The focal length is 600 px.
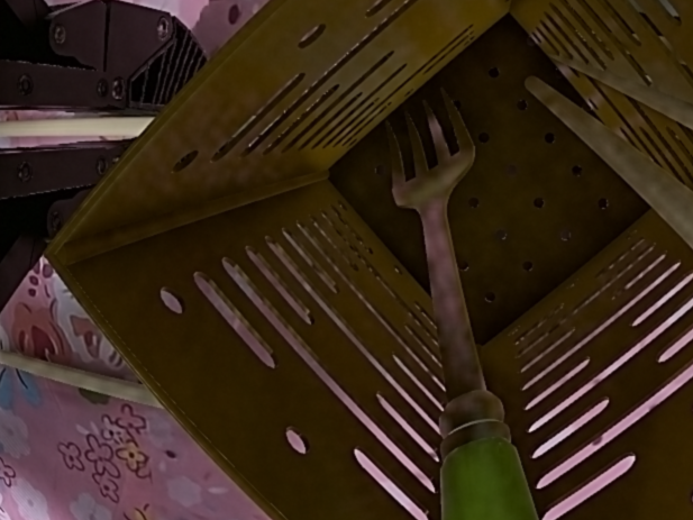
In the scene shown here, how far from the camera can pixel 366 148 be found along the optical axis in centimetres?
18.0

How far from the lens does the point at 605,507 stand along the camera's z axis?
0.075 metres

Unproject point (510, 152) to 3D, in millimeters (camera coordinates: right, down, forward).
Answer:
(48, -32, 171)

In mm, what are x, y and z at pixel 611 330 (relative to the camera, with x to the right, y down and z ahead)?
(57, 16, 122)

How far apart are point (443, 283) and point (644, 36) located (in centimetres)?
5.6

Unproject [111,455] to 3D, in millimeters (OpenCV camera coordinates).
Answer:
(-100, 83, 234)

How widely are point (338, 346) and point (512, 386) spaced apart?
0.053 meters

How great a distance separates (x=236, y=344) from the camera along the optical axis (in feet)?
0.276

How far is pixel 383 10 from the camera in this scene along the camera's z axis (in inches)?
3.08

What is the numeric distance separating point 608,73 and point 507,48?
2.12 inches

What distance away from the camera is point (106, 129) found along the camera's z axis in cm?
19.6

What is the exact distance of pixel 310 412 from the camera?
8.7 cm

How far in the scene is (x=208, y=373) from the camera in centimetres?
7.4

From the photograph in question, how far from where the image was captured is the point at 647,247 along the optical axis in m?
0.144

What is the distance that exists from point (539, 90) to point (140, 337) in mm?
122

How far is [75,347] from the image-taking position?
0.227m
